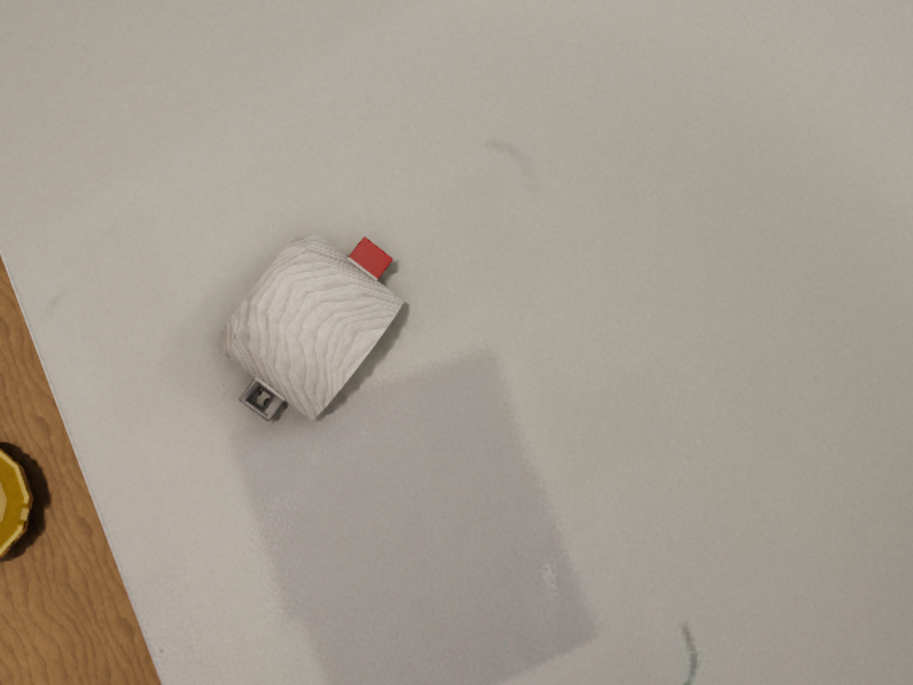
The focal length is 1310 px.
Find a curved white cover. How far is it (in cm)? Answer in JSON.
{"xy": [306, 320], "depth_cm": 67.3}
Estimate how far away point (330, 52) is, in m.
0.743
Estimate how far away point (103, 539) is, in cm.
76.9
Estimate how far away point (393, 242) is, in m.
0.738
